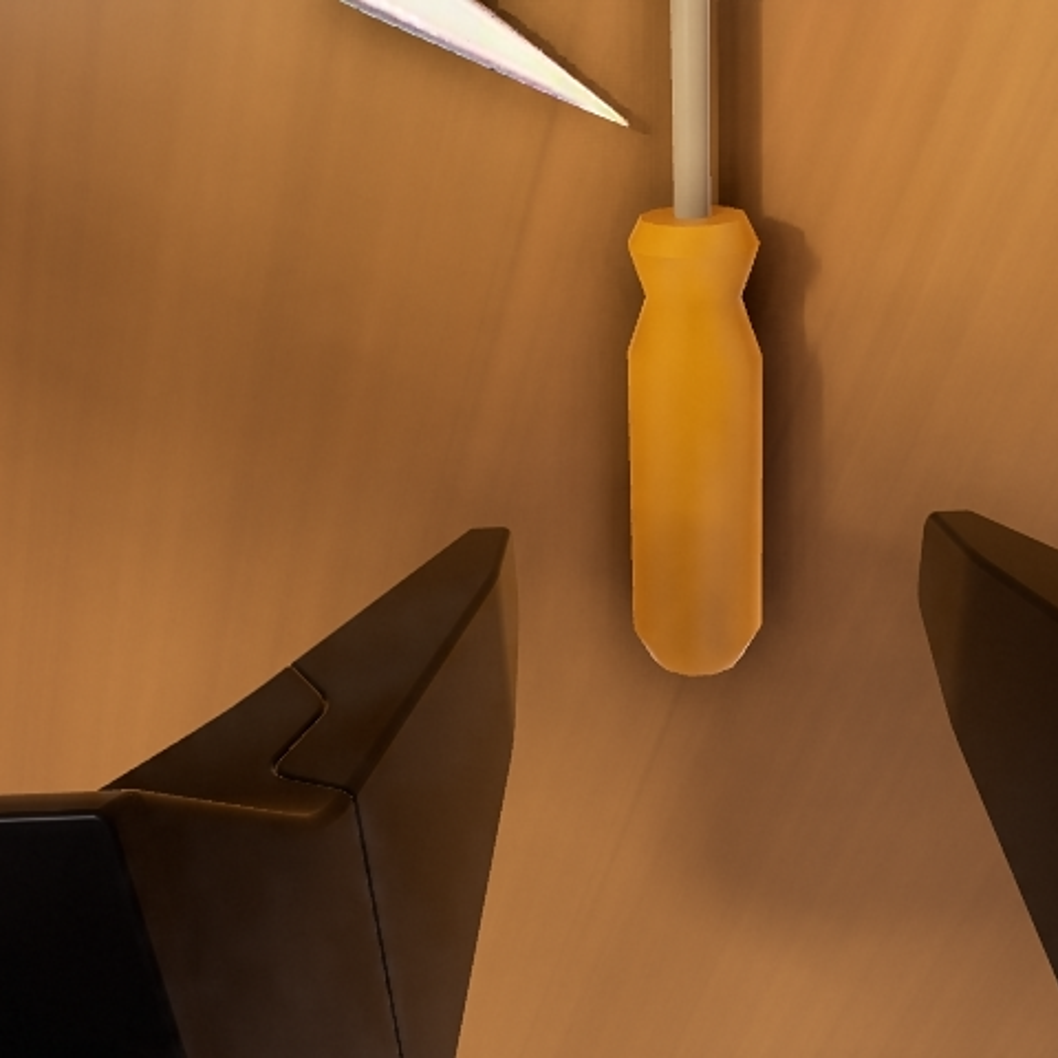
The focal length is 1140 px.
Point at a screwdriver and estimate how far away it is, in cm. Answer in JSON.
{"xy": [702, 311], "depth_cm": 12.6}
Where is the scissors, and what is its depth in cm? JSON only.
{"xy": [439, 18], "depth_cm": 12.0}
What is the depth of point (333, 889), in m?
0.06
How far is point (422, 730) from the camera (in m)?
0.08
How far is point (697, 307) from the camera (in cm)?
12.6
